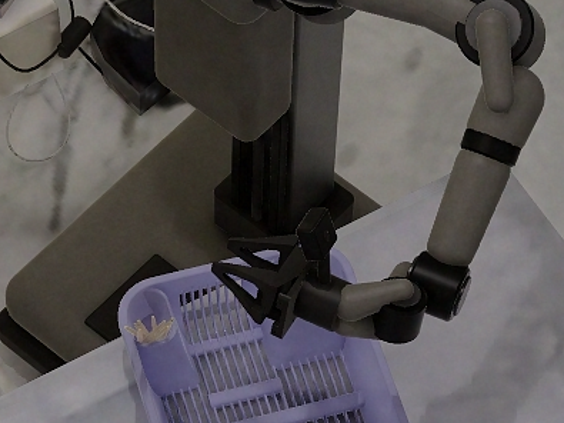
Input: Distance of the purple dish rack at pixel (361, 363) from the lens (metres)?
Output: 3.52 meters
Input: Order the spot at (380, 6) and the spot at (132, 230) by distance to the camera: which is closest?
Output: the spot at (380, 6)
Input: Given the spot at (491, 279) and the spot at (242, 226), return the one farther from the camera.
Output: the spot at (242, 226)
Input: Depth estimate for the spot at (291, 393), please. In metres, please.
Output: 3.53 meters
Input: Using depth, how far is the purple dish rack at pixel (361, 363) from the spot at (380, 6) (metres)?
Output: 0.43 meters
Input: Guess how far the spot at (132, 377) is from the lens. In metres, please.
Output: 3.55 meters
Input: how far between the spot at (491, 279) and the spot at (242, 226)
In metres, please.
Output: 0.70 meters
